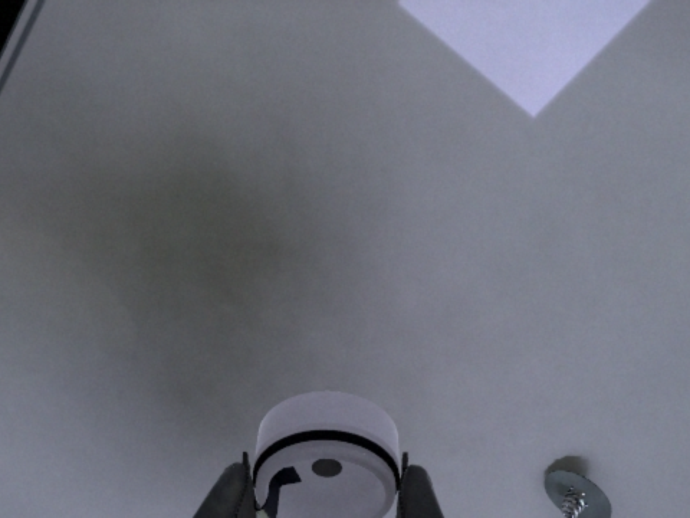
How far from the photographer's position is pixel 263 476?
0.375 feet

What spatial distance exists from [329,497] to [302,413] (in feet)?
0.07

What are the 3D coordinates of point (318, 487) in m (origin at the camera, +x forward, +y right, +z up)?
(0.126, -0.005, -0.044)

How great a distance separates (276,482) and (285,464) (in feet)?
0.05

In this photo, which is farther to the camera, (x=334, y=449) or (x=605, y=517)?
(x=605, y=517)

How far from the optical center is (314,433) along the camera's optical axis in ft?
0.37

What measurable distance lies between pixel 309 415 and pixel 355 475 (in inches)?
0.69

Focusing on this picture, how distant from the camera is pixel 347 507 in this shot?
0.415 ft

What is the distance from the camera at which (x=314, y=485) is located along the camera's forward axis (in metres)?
0.13

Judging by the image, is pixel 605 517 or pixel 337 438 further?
pixel 605 517

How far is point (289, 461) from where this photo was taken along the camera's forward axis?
0.11 metres

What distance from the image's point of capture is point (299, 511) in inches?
4.93

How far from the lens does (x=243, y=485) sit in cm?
11.1

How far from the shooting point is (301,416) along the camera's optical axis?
4.56 inches

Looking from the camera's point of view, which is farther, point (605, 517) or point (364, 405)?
point (605, 517)

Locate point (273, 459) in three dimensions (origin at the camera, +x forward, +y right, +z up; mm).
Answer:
(113, -12, -34)

